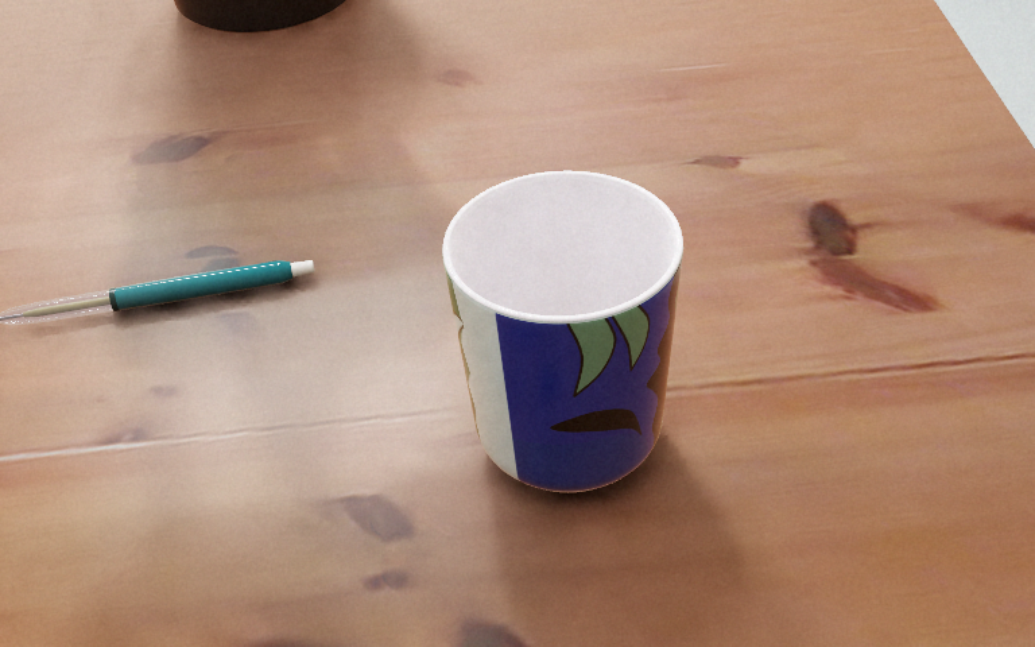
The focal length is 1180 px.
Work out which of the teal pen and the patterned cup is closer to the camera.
patterned cup

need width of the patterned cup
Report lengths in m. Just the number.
0.074

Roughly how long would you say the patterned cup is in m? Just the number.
0.117

